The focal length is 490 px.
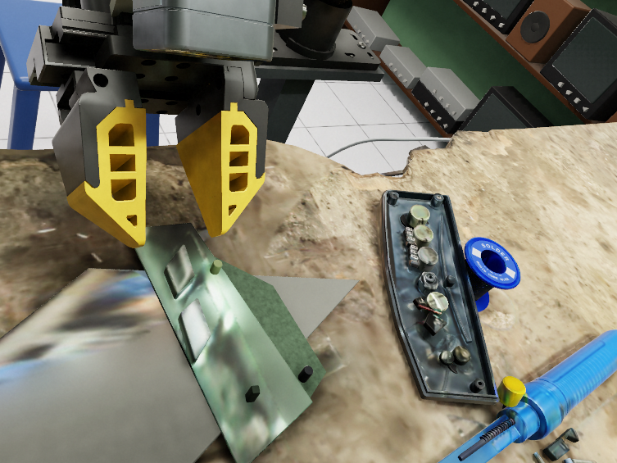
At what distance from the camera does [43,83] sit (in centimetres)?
23.7

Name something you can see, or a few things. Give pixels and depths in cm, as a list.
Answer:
- blue solder spool [490,262]: 38.9 cm
- blue desoldering pump [522,404]: 31.6 cm
- black clip [556,448]: 32.2 cm
- dark elongated panel [423,271]: 37.0 cm
- green board [265,374]: 27.1 cm

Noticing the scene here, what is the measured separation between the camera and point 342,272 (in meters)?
0.357

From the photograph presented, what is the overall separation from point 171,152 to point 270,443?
21.8cm

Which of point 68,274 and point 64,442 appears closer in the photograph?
point 64,442

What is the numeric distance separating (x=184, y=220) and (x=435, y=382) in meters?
0.197

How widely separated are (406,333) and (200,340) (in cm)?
14.2

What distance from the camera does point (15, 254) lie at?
0.268 m

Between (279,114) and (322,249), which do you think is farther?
(279,114)

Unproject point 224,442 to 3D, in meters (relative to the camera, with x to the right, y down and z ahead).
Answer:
(-0.042, 0.106, 0.249)

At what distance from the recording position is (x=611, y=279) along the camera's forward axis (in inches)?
19.83

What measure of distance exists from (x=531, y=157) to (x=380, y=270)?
35.2cm

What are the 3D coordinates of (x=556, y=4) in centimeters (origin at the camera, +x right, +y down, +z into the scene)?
(90.3, -82.6, 178.2)

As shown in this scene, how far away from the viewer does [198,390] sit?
0.831 feet

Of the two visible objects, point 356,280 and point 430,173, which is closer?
point 356,280

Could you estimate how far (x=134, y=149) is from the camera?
0.212m

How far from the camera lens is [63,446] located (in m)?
0.214

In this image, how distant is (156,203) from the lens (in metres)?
0.329
